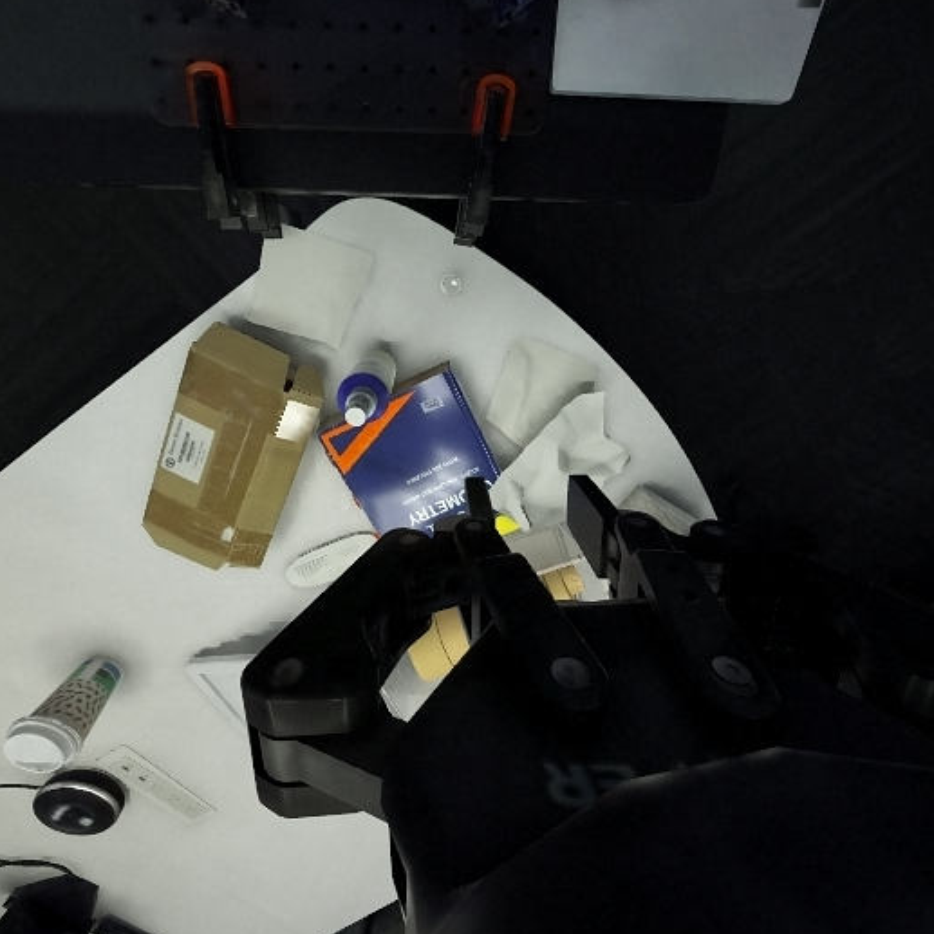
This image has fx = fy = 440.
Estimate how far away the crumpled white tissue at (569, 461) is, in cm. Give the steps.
Physical size ≈ 17.3 cm
Edge pixels: (511, 520), (603, 428)
Size in the image = sqrt((603 - 511)^2 + (520 - 428)^2) = 130 px
Depth = focal length * physical size / size in the image = 440 * 17.3 / 130 = 58.6 cm
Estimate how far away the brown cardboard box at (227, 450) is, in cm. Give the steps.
Physical size ≈ 15.5 cm
Edge pixels: (168, 428), (294, 475)
Size in the image = sqrt((294 - 168)^2 + (475 - 428)^2) = 134 px
Depth = focal length * physical size / size in the image = 440 * 15.5 / 134 = 50.9 cm
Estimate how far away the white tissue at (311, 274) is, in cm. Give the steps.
Physical size ≈ 11.6 cm
Edge pixels: (293, 334), (322, 238)
Size in the image = sqrt((322 - 293)^2 + (334 - 238)^2) = 100 px
Depth = focal length * physical size / size in the image = 440 * 11.6 / 100 = 51.0 cm
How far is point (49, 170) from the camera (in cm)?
35.4
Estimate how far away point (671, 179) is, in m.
0.37
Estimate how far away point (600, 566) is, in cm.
13.7
